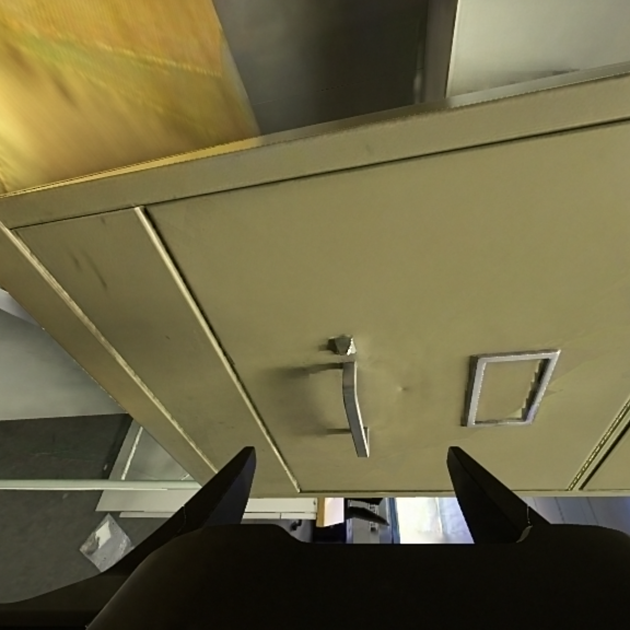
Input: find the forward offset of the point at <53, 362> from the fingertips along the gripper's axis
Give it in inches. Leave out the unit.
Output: 8.2
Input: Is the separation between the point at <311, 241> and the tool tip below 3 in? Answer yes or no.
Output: no
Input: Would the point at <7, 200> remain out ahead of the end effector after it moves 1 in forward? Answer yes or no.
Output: yes
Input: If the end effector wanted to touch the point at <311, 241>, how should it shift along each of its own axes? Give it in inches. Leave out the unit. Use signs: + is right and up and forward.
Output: -0.8, 3.5, 2.4
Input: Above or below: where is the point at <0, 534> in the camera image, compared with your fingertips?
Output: below
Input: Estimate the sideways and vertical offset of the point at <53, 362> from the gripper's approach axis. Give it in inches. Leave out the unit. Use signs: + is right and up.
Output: -14.1, -2.5
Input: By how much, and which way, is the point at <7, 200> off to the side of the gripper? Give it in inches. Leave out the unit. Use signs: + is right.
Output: -7.3
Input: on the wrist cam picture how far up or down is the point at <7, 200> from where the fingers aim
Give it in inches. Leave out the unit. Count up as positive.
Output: 4.4
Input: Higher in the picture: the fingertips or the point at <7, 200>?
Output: the point at <7, 200>
